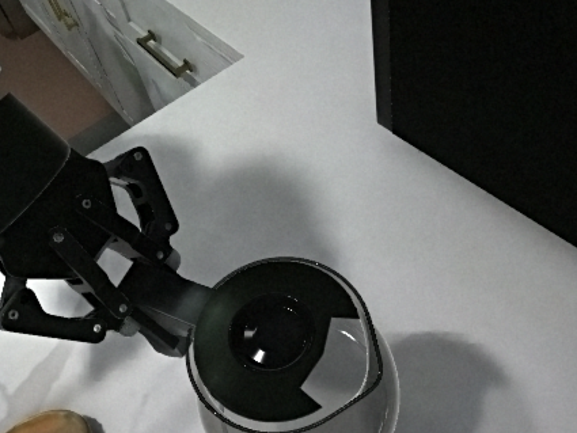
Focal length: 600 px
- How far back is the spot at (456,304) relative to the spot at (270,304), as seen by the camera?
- 5.9in.
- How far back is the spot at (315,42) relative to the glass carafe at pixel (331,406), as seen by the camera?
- 12.7in.
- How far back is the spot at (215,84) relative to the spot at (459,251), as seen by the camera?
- 7.1in.
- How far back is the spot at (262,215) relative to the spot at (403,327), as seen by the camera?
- 3.4in.
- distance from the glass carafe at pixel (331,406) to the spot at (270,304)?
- 3.8in.
